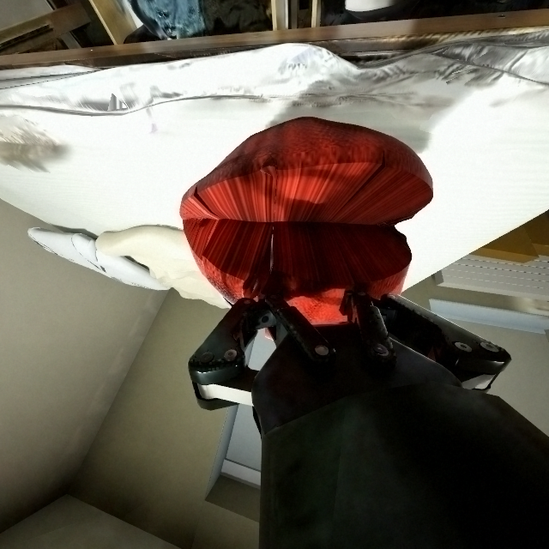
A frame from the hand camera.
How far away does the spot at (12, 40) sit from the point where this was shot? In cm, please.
80.1

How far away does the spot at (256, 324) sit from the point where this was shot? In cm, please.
11.8

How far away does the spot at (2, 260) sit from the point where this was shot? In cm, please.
89.3

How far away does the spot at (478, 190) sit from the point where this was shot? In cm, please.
32.7

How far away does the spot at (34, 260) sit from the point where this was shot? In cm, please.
99.9

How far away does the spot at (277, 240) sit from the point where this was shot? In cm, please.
16.6

